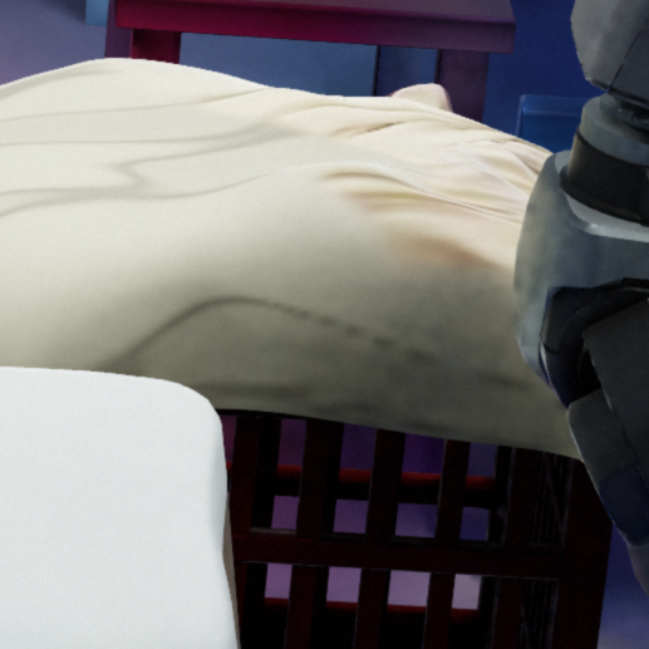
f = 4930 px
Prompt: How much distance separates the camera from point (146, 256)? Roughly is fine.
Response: about 10 feet

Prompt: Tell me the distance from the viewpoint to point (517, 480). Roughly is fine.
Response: about 11 feet

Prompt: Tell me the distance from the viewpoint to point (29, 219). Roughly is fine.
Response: about 11 feet

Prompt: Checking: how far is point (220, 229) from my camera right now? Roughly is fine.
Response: about 11 feet

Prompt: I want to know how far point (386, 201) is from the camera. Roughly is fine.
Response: about 10 feet

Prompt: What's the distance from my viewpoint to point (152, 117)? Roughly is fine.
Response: about 11 feet

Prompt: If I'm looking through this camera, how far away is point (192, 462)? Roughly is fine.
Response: about 10 feet

